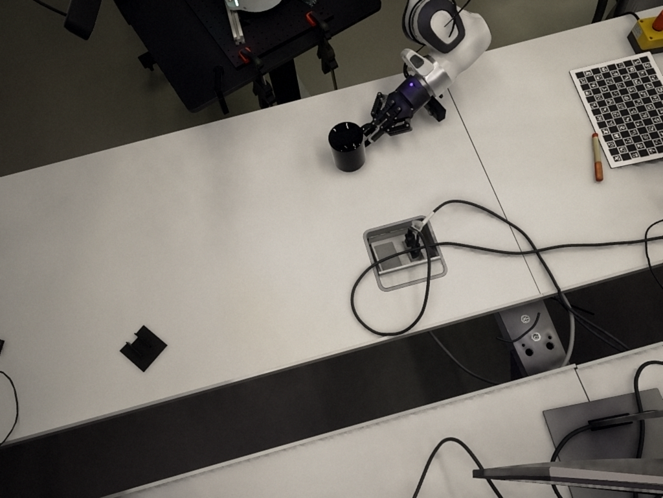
Which of point (149, 142) and the black mug near (347, 148) is at the front, depth-wise? Answer: black mug near (347, 148)
How far off is point (428, 57) from whoever took this picture? Use millimeters. Just the number. Answer: 1022
Checking: how far is the checkered calibration board near (625, 130) from my camera right now? Use millimeters. Just the number. Answer: 1102
Checking: how far is the small flat black rectangle near (144, 352) from my camera right now? Use millimeters. Just the number. Answer: 993
Now find how far the small flat black rectangle near (144, 352) is from the checkered calibration board near (625, 130). Use millimeters. Just the number. Answer: 1251
How far does the camera sit from point (526, 259)? Use millimeters. Just the number. Answer: 1013
